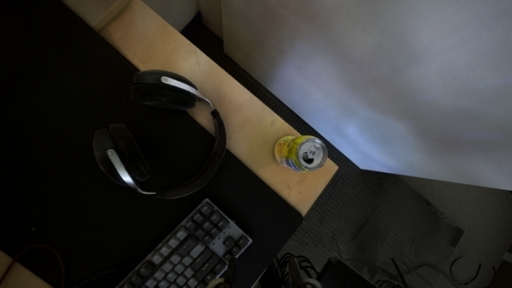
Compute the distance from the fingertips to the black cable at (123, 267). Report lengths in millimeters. 322
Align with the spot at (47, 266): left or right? left
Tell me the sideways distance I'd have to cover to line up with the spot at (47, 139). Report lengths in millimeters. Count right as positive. -397
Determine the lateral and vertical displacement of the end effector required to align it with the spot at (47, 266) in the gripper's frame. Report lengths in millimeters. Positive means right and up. (-391, -96)
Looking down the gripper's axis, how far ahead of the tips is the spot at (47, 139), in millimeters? 153
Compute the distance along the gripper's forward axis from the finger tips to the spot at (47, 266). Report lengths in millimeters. 162
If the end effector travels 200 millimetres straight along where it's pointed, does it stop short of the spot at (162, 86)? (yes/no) no
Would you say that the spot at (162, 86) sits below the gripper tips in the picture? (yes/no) no
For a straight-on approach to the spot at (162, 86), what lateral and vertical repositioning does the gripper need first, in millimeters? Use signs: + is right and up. (-154, +217)
